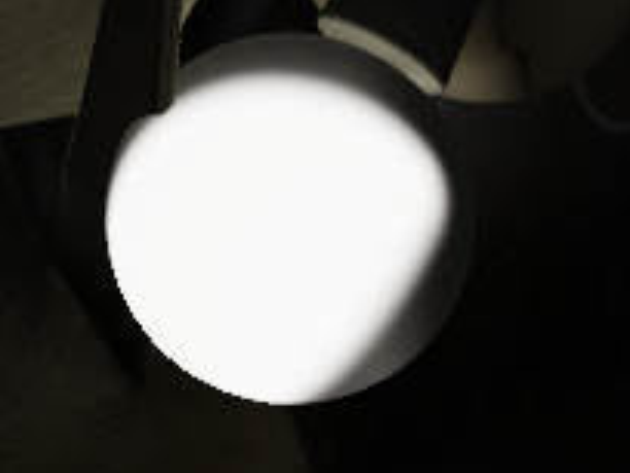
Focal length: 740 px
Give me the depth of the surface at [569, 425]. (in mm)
The surface at [569, 425] has a depth from the camera of 401mm.
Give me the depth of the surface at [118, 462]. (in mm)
The surface at [118, 462] has a depth from the camera of 265mm.
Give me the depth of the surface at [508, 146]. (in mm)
The surface at [508, 146] has a depth from the camera of 453mm.
